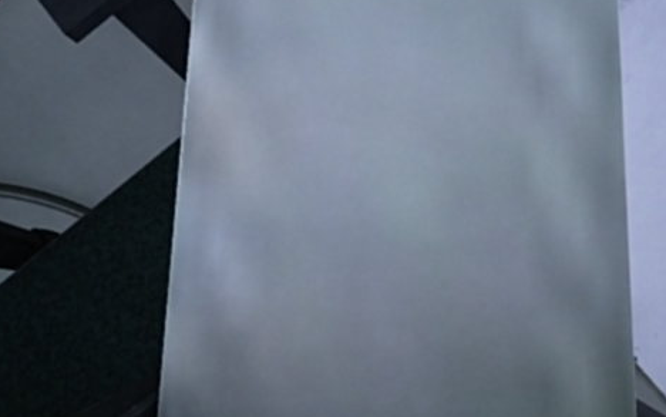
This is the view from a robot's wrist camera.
[request] Of the two, pixel column 298, row 195 and pixel column 659, row 285, which is closest to the camera?
1: pixel column 659, row 285
2: pixel column 298, row 195
[reply] 2
[request] Between pixel column 659, row 285 and pixel column 430, row 310, how far is it?
1: 41.1 cm
2: 26.5 cm
3: 17.1 cm
4: 63.7 cm
[reply] 2
[request] Range to pixel column 508, row 204?
1: 2.1 cm
2: 6.1 cm
3: 3.6 cm
[reply] 2
[request] Under 9.3 cm from the camera, pixel column 329, row 406?
1: No
2: Yes
[reply] 2
[request] What is the true 3D distance from pixel column 298, row 195 to pixel column 191, row 211?
[reply] 1.9 cm
[request] the depth at pixel column 352, row 207?
1: 3.7 cm
2: 6.3 cm
3: 18.6 cm
4: 10.9 cm
[reply] 2
[request] Estimate depth: pixel column 430, row 310.
1: 17.9 cm
2: 10.3 cm
3: 6.0 cm
[reply] 3
